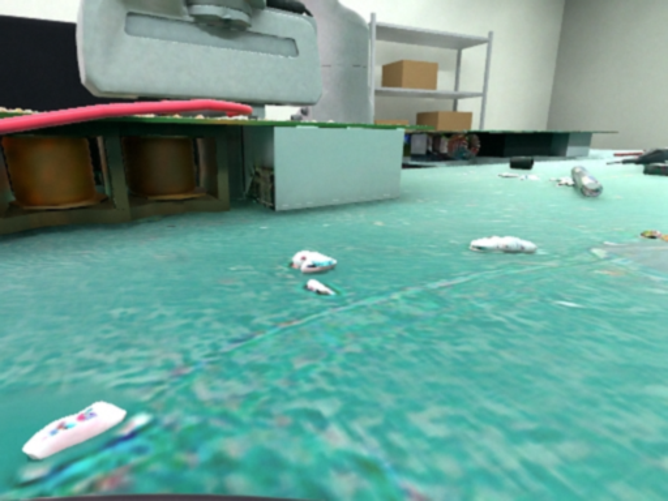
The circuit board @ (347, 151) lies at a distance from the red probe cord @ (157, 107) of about 8.1 cm.
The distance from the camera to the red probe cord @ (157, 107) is 12.6 cm.
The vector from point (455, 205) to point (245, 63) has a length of 23.8 cm.
